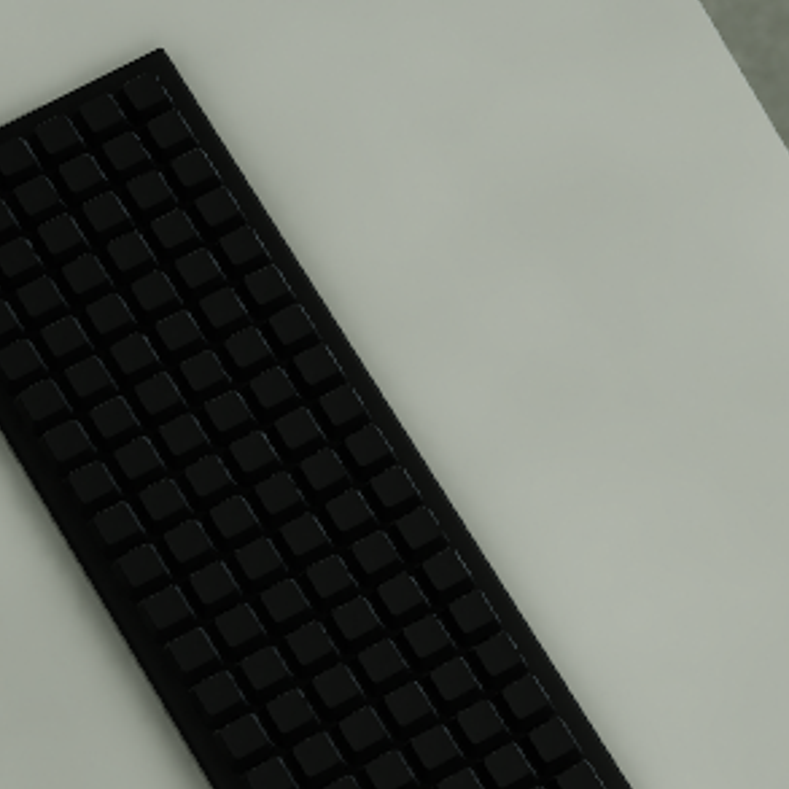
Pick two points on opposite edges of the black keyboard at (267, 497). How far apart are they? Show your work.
Physical size ~ 13.0 cm
Edges: (97, 598), (398, 420)
Size in pixels = sqrt((398 - 97)**2 + (598 - 420)**2) = 350 px
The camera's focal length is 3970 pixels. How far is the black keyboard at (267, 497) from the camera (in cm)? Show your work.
Depth = focal length * physical size / size in pixels = 3970 * 13.0 / 350 = 147.5 cm
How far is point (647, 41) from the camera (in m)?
1.567
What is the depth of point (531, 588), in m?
1.471
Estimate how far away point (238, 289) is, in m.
1.500
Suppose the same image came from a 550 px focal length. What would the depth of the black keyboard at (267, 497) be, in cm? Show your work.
Depth = focal length * physical size / size in pixels = 550 * 13.0 / 350 = 20.4 cm
